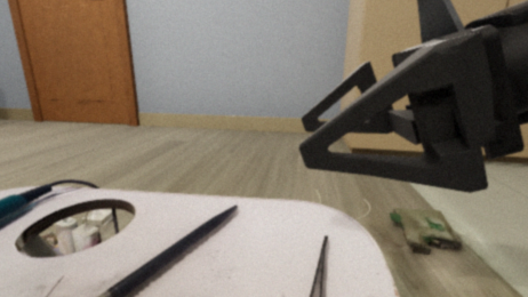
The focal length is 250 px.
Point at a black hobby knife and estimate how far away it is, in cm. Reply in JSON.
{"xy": [151, 267], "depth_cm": 15.5}
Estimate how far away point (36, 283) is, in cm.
15.2
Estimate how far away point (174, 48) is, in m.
1.70
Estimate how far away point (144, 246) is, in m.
0.19
